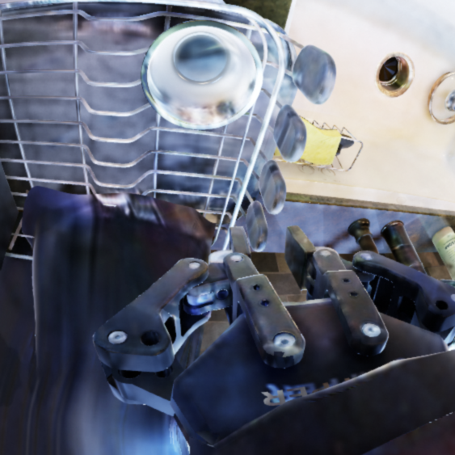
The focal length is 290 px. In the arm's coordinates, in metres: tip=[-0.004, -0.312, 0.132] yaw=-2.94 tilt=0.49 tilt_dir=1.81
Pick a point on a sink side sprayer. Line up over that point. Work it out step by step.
Sink side sprayer: pixel (362, 227)
Where the gripper would land: (232, 107)
Error right in the picture ≈ 0.263 m
Error up in the picture ≈ -0.254 m
Picture right, in the arm's axes = (cos(yaw), sin(yaw)) = (cos(-2.94), sin(-2.94)) = (-0.980, -0.200)
Picture up, in the arm's axes = (-sin(yaw), cos(yaw)) = (0.200, -0.980)
Move = error right × picture right + error up × picture up = 0.263 × (-0.980, -0.200) + (-0.254) × (0.200, -0.980) = (-0.309, 0.196) m
Goal = tip + move = (-0.004, -0.312) + (-0.309, 0.196) = (-0.313, -0.116) m
Length of the move = √((-0.309)² + 0.196²) = 0.366 m
Lined up to begin with (within 0.02 m)? 0.366 ≥ 0.02, so no
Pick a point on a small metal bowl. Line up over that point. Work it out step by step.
Small metal bowl: pixel (201, 68)
Where the gripper would land: (232, 107)
Error right in the picture ≈ -0.031 m
Error up in the picture ≈ 0.046 m
Picture right, in the arm's axes = (cos(yaw), sin(yaw)) = (cos(-2.94), sin(-2.94)) = (-0.980, -0.200)
Picture up, in the arm's axes = (-sin(yaw), cos(yaw)) = (0.200, -0.980)
Move = error right × picture right + error up × picture up = -0.031 × (-0.980, -0.200) + 0.046 × (0.200, -0.980) = (0.040, -0.039) m
Goal = tip + move = (-0.004, -0.312) + (0.040, -0.039) = (0.036, -0.351) m
Length of the move = √(0.040² + (-0.039)²) = 0.056 m
Lined up to begin with (within 0.02 m)? 0.056 ≥ 0.02, so no
